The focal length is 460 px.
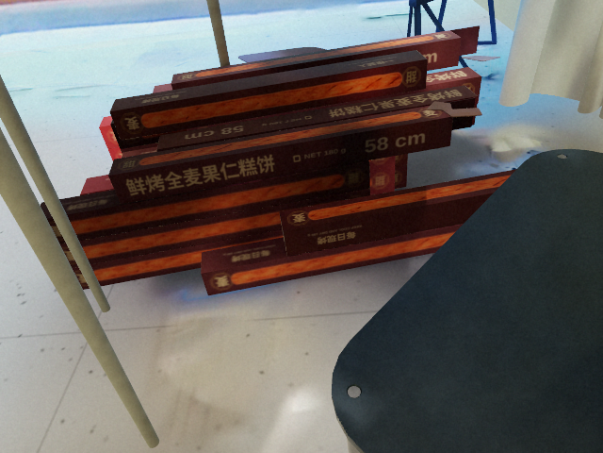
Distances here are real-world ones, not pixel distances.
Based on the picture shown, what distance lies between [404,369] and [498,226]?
8.95 inches

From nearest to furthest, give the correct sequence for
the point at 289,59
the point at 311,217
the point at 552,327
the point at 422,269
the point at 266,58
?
the point at 552,327
the point at 422,269
the point at 311,217
the point at 289,59
the point at 266,58

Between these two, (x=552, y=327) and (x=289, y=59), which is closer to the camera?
(x=552, y=327)

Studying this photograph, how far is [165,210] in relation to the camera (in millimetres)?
810

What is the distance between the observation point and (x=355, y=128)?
0.793 metres

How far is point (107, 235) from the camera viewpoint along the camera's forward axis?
82.2 cm

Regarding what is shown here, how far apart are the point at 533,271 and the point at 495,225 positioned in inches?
3.11

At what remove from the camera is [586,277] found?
17.65 inches

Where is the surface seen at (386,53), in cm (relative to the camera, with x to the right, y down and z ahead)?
(17.4, -35.3, 92.9)

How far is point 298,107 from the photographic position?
2.870ft

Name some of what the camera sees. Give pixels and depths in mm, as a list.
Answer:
- long carton (417, 216): 805 mm

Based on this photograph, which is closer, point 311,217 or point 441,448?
point 441,448

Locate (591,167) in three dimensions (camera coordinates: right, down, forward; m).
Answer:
(0.377, -0.077, 0.593)

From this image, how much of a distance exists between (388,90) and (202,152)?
0.379m

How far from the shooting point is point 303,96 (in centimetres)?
86.4

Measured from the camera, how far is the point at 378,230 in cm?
81.0

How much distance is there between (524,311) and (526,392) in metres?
0.086

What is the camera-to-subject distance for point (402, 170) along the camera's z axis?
1015 millimetres
